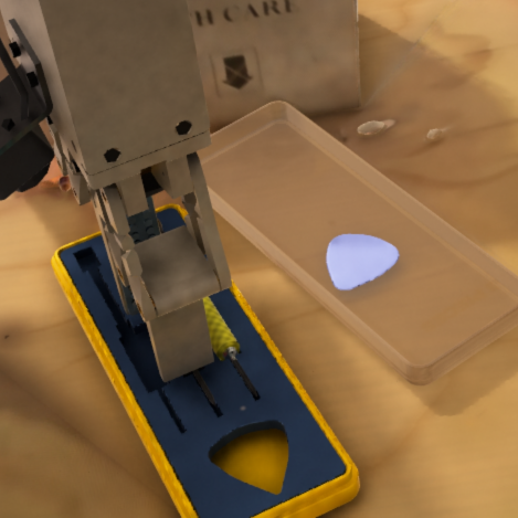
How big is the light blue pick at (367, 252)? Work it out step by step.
Actual size ≈ 2.9 cm
Opposite edges: (328, 268), (391, 244)
Apparent size = √((391 − 328)² + (268 − 244)²) = 67 px
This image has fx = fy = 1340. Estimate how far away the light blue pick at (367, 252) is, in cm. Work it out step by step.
Distance from the camera = focal length × actual size ÷ apparent size = 1340 × 2.9 ÷ 67 = 58.0 cm
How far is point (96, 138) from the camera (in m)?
0.39
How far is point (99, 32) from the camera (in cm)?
36.7
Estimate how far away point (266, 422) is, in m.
0.48
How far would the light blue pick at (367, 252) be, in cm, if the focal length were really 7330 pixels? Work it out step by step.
Distance from the camera = focal length × actual size ÷ apparent size = 7330 × 2.9 ÷ 67 = 317.3 cm
